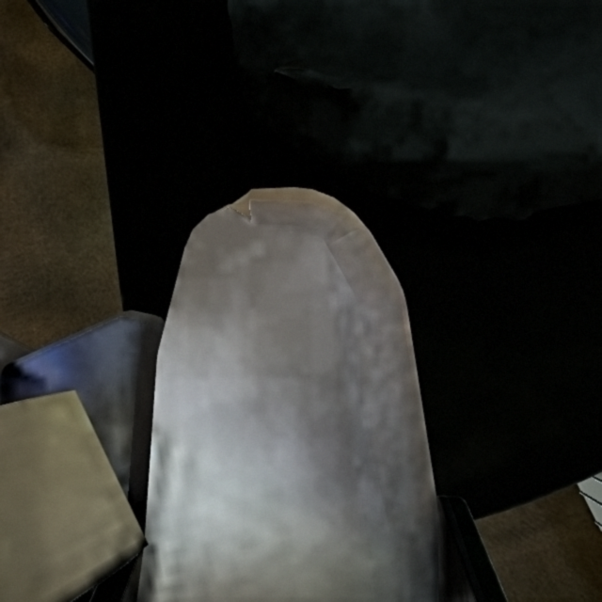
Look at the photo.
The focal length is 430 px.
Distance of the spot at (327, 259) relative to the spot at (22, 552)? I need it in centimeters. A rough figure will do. That's roughly 7 centimeters.
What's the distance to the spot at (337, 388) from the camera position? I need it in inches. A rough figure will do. Around 3 inches.
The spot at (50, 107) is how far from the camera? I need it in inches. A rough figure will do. The camera is 30 inches from the spot at (50, 107).
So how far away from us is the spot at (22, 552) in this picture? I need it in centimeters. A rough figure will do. Approximately 7 centimeters.
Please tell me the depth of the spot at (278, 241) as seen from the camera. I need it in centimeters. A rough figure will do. Its depth is about 9 centimeters.
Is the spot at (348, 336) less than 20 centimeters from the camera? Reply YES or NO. YES
